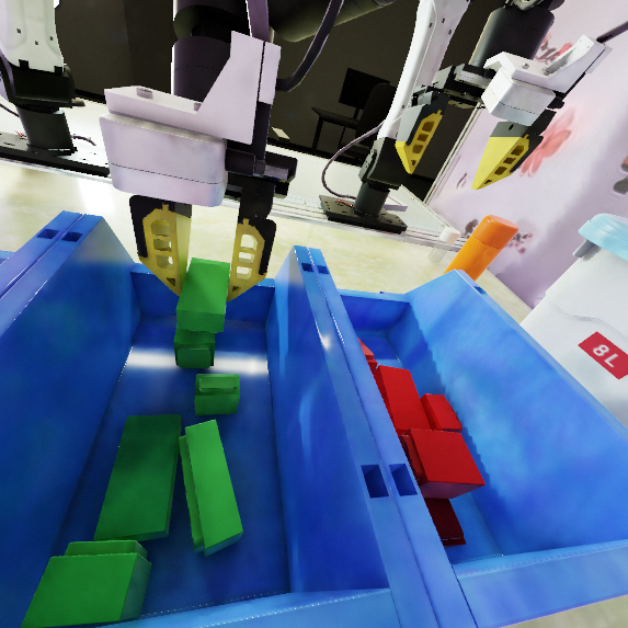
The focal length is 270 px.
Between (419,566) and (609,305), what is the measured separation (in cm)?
27.1

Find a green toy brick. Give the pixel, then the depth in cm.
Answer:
(198, 316), 17.6 cm

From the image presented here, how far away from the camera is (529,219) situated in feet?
2.074

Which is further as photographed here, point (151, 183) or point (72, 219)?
point (72, 219)

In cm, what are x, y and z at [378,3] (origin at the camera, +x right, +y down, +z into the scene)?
(2.4, -13.3, 12.7)

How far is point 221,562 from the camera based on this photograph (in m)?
0.136

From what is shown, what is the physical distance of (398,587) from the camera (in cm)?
7.2

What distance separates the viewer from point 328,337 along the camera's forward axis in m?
0.140

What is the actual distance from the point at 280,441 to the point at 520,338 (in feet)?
0.602

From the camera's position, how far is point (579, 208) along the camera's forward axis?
55.5cm

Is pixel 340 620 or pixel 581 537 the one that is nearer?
pixel 340 620

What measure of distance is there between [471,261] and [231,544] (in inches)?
19.46

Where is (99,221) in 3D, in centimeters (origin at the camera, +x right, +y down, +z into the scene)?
(-14.0, -5.8, 15.6)

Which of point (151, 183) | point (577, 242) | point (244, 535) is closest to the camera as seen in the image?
point (151, 183)

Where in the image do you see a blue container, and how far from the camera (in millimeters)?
(593, 478), 158 millimeters

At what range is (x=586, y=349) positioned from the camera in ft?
0.840

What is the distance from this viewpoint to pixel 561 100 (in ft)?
0.882

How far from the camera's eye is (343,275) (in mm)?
428

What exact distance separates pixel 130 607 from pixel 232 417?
113 millimetres
